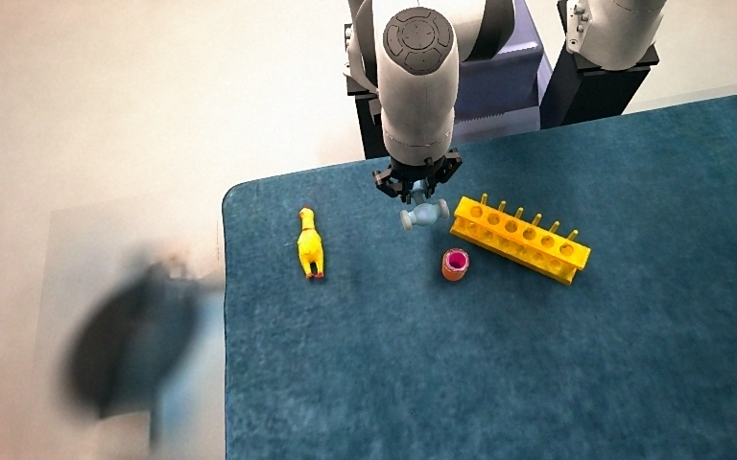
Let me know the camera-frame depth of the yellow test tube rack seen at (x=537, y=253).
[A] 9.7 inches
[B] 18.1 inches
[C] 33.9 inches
C
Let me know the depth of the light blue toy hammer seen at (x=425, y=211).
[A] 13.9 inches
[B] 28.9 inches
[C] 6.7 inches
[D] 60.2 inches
B
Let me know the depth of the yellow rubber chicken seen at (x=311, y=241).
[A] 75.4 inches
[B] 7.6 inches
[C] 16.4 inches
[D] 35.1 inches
D
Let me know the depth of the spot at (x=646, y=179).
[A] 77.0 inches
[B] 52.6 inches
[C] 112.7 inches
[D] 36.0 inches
D
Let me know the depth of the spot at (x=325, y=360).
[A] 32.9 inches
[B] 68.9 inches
A
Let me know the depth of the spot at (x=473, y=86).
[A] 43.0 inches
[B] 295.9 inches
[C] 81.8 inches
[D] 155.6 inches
A
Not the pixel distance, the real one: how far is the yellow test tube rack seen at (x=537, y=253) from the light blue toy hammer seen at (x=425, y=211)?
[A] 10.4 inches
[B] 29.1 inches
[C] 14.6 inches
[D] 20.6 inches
A
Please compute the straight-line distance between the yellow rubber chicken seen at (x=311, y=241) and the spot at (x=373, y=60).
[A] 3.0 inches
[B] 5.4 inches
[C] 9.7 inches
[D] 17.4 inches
D
